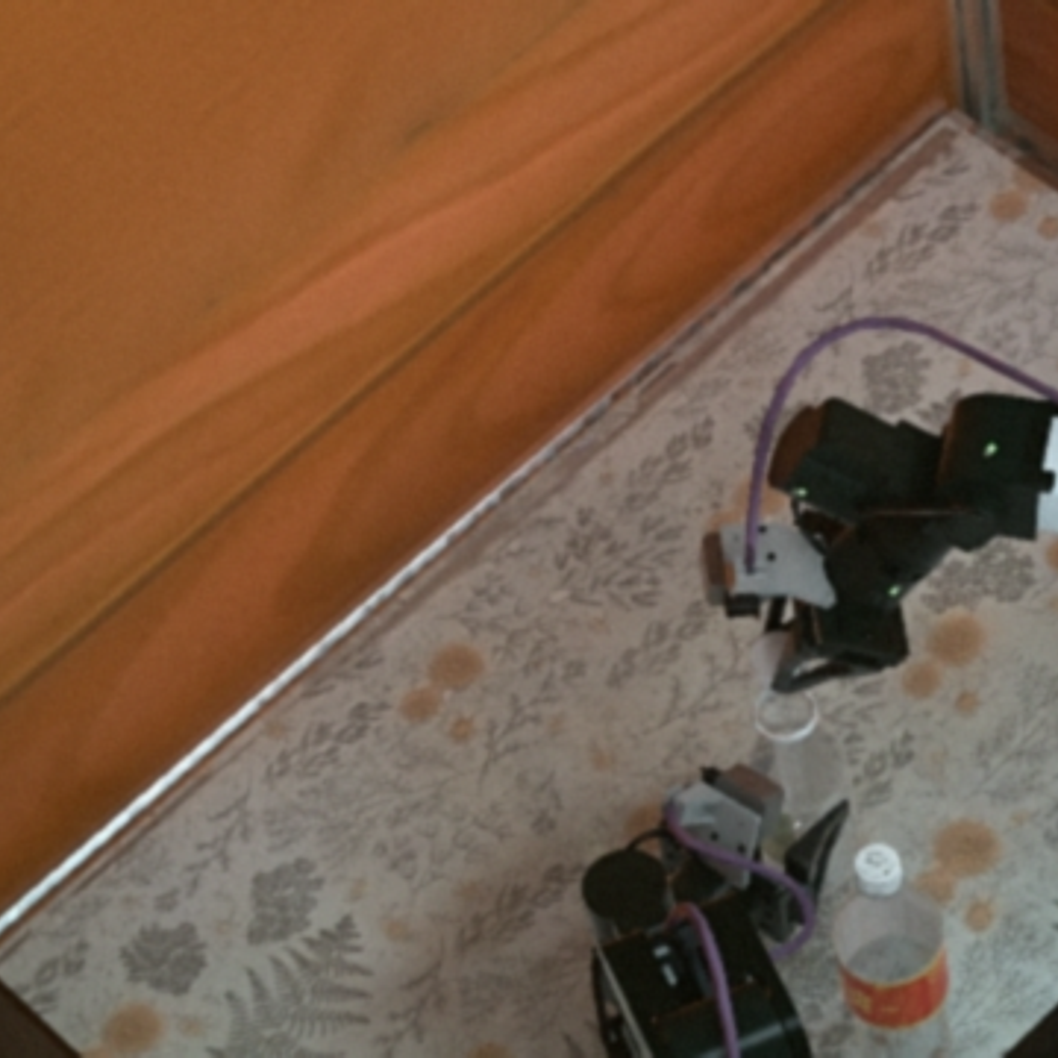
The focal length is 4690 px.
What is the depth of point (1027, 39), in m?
3.562
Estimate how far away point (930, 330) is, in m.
2.905
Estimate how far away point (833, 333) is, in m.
2.923
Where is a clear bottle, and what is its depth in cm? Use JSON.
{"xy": [903, 965], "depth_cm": 297.2}
